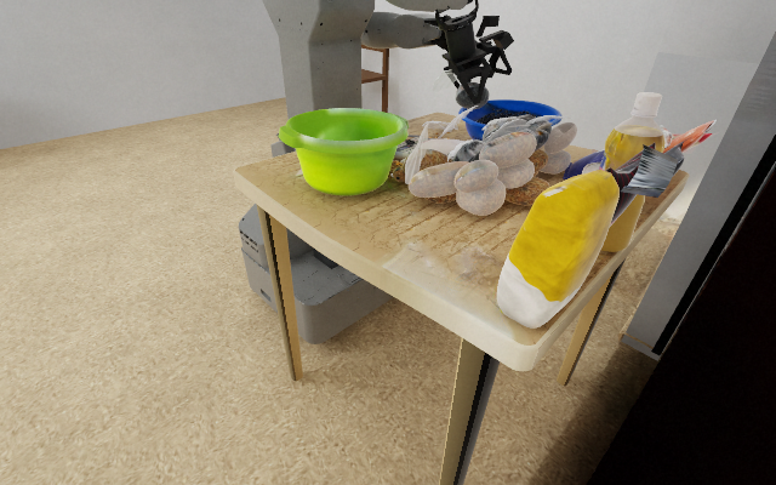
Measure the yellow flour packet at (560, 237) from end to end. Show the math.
Physical size ≈ 21.0 cm
Opposite edges: (518, 322), (594, 171)
Size in the image = √((594 − 518)² + (322 − 171)²) = 169 px
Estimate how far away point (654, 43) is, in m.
2.075
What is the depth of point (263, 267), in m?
1.503
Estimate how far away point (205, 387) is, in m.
1.337
